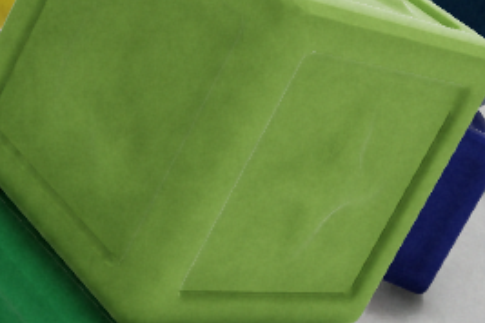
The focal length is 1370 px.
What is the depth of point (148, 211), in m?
0.191
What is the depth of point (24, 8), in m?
0.216
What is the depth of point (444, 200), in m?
0.412
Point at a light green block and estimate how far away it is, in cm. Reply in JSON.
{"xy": [246, 133], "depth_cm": 18.6}
